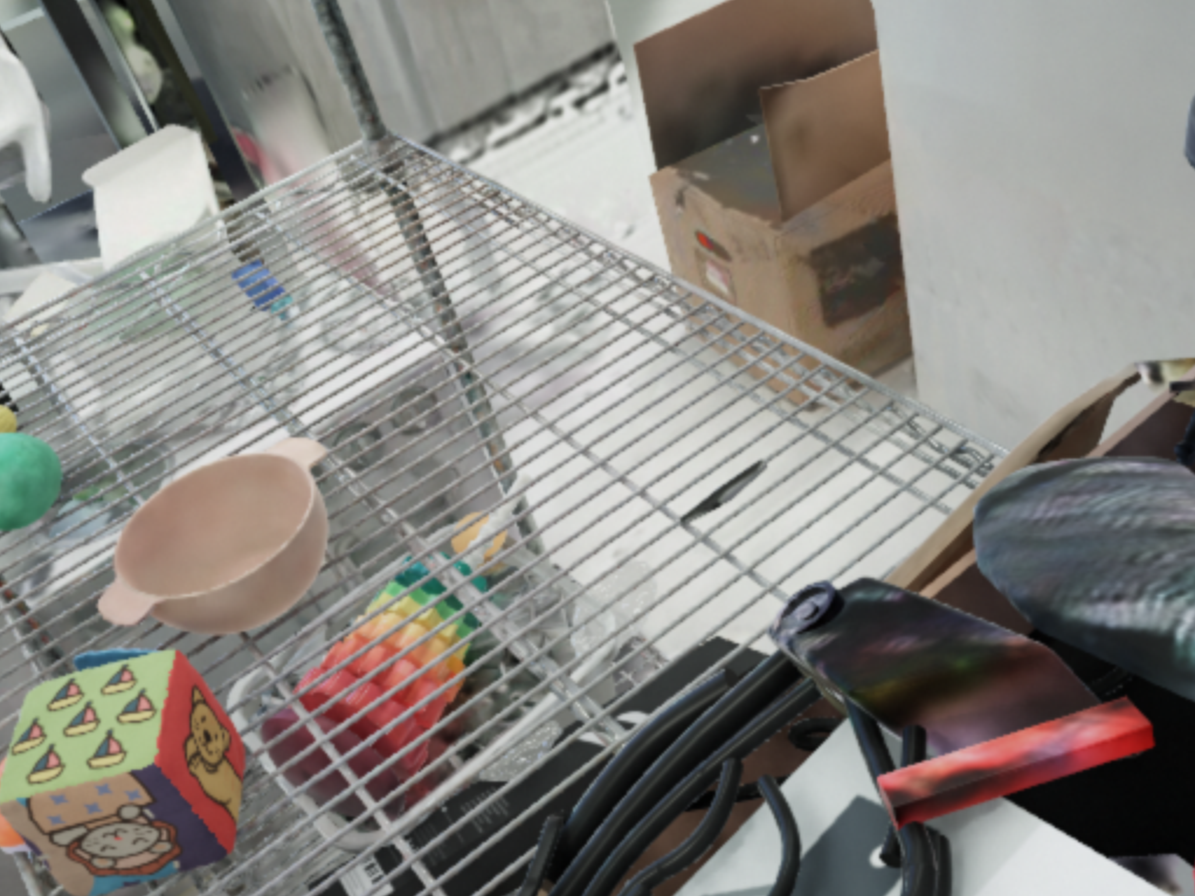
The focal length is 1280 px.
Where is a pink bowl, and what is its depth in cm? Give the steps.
Pixel: (188, 553)
Edge pixels: (119, 536), (326, 536)
Span in pixels = 326 - 119 = 207 px
Physical span ≈ 12.3 cm
Distance = focal length × physical span / span in pixels = 1280 × 12.3 / 207 = 76.1 cm
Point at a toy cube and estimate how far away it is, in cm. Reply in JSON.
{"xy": [148, 773], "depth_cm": 57.7}
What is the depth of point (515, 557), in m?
1.435
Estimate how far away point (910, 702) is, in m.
0.284
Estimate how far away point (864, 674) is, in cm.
28.8
